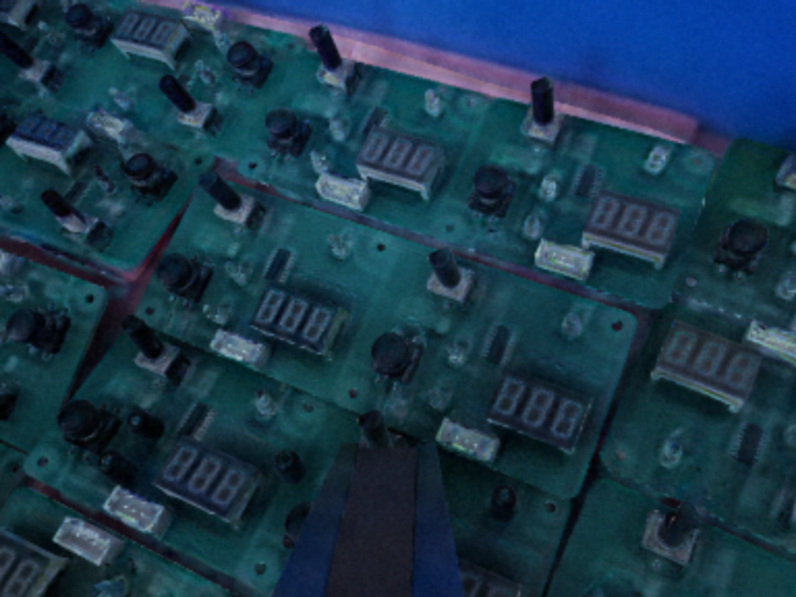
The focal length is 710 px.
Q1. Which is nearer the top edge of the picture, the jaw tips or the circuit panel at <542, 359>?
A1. The circuit panel at <542, 359> is nearer the top of the picture than the jaw tips.

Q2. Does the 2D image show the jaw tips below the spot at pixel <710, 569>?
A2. No.

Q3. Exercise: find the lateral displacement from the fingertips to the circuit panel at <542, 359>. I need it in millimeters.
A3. 39 mm to the right.

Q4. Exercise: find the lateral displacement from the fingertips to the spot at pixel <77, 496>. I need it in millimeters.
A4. 83 mm to the left.

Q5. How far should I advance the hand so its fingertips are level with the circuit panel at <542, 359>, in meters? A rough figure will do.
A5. About 0.03 m, forward only.

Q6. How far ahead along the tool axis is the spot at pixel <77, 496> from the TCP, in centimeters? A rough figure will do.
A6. Roughly 2 cm ahead of the tips.

